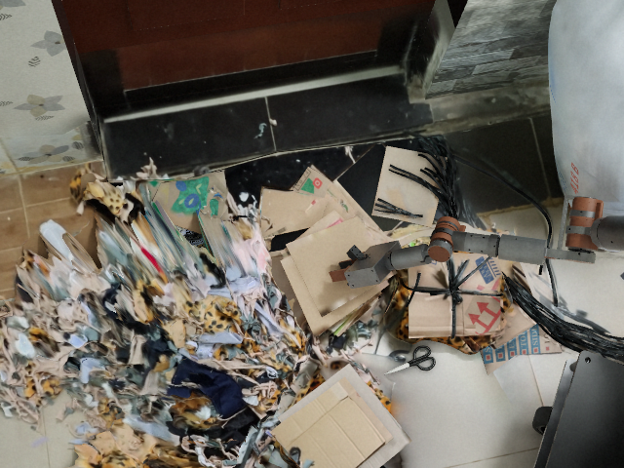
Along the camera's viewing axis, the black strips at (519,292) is 2.5 m out.
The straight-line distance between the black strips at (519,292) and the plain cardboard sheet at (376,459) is 0.6 m.
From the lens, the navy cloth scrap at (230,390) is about 2.3 m away.
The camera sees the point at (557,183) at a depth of 2.6 m.
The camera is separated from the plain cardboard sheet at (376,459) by 2.3 m.
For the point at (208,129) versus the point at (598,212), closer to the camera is the point at (598,212).
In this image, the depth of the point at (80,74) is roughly 2.2 m.
